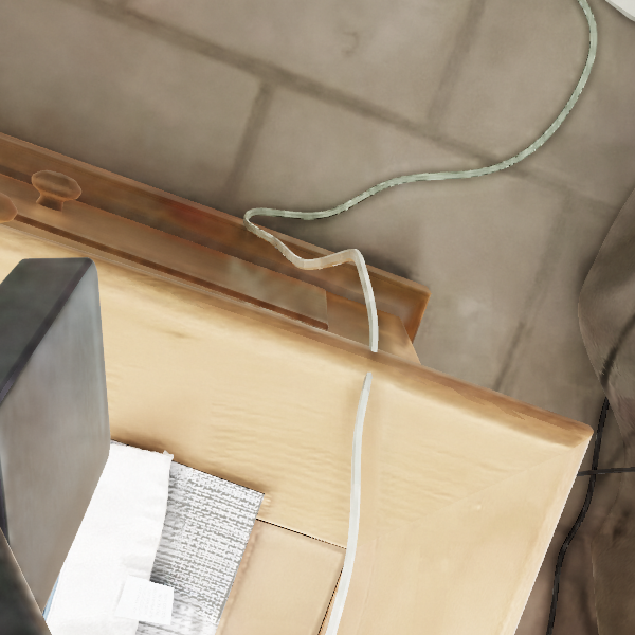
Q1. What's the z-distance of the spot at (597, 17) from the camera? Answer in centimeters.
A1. 114.8 cm

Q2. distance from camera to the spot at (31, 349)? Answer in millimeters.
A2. 101 mm

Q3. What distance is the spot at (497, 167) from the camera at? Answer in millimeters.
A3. 1165 mm

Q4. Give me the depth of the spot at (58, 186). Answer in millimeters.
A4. 921 mm

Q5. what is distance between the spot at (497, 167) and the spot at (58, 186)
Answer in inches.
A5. 16.9 in

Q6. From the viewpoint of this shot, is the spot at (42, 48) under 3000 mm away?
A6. yes

